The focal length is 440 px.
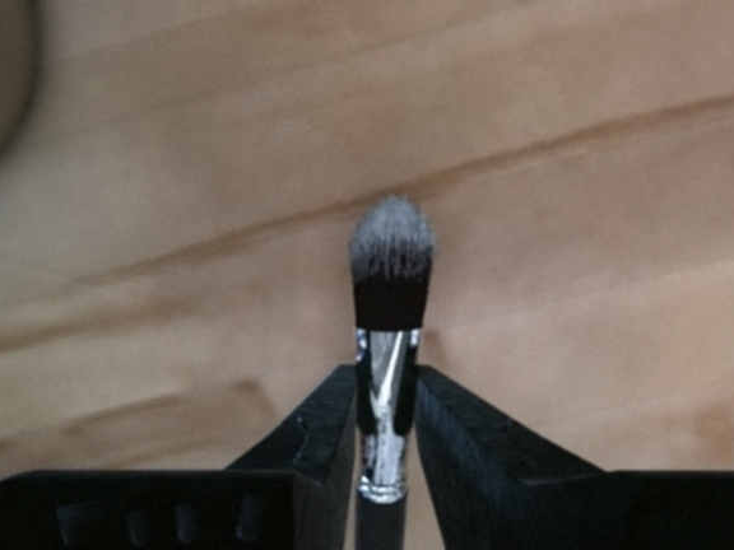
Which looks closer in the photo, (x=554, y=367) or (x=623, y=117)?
(x=623, y=117)

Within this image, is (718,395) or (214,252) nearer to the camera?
(214,252)

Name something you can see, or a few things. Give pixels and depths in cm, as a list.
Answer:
- thick makeup brush (394, 227): 9.0 cm

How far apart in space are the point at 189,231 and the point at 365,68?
0.071m

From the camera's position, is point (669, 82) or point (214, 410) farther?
point (214, 410)

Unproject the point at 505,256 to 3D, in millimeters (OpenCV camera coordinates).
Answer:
(44, -6, 142)

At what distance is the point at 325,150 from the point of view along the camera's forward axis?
0.131m

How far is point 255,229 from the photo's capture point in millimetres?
136

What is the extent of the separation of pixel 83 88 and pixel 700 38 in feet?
0.571

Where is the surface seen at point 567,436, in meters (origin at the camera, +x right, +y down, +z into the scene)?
(0.071, 0.058, 0.161)

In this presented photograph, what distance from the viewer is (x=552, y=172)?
136 millimetres

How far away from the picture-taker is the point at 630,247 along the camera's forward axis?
0.143 metres

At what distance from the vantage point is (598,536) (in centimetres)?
4.3

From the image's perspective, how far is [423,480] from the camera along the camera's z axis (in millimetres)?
164

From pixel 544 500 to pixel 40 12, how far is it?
0.525 ft

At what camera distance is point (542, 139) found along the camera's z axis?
13.3 centimetres

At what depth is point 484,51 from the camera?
0.413 ft

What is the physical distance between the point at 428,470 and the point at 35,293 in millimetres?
131
